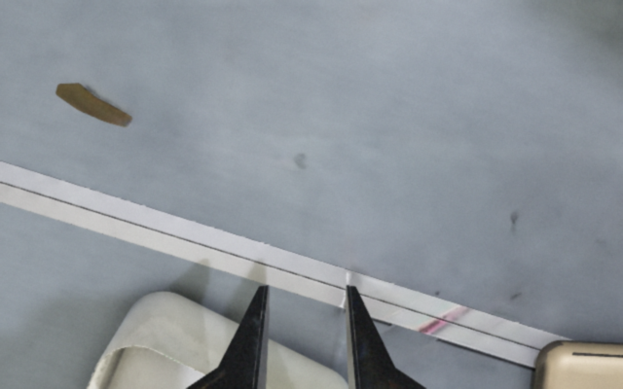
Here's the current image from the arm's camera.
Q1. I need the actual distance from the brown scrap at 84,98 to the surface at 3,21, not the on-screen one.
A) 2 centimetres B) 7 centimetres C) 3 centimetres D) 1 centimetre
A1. C

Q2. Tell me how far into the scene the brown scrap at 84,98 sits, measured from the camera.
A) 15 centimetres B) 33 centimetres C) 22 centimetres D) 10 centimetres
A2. C

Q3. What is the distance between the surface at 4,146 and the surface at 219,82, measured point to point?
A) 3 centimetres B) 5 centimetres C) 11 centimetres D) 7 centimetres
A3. D

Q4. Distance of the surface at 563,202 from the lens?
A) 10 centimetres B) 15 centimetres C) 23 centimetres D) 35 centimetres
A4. C

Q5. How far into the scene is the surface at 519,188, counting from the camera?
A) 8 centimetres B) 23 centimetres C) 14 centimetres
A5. B

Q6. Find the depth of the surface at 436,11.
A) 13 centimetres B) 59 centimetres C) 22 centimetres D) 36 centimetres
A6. C

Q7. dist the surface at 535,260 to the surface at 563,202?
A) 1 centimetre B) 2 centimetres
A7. B

